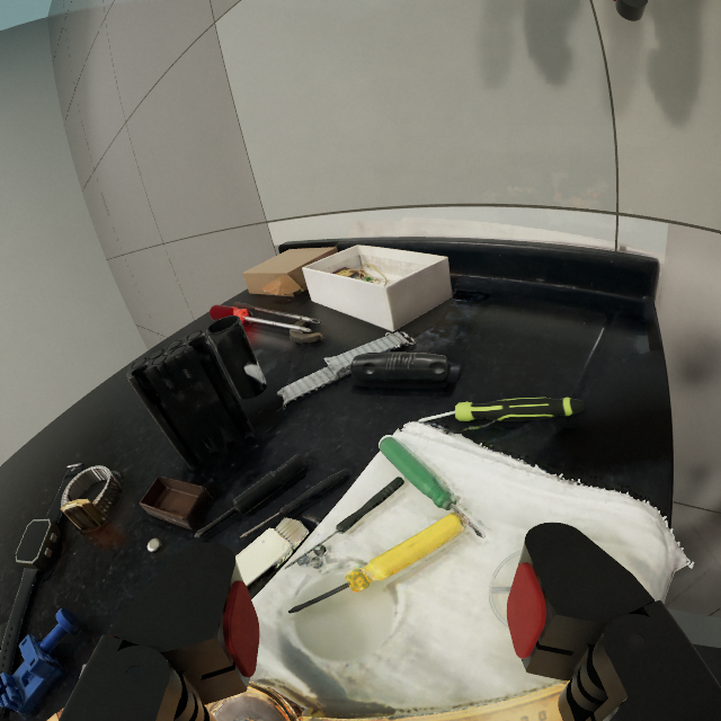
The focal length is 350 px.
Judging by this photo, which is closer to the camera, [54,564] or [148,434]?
[54,564]

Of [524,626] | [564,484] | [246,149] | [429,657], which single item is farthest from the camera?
[246,149]

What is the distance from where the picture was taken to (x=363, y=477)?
0.205 m

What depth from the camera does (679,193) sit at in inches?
9.01

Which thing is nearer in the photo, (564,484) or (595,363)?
(564,484)

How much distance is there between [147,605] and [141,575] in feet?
0.408

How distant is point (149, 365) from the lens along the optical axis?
201mm

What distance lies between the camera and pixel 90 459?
27.1cm

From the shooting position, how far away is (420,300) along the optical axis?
0.360 m

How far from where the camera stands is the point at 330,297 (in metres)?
0.418

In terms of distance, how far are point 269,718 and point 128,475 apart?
0.752ft

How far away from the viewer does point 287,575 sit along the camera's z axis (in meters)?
0.156

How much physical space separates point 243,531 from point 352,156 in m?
0.487

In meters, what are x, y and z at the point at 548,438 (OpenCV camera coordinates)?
(0.119, 0.050, 0.198)

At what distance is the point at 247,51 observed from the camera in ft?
1.383

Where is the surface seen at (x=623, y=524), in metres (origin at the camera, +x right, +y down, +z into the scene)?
(0.136, 0.084, 0.132)

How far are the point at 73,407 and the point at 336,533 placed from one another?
437 millimetres

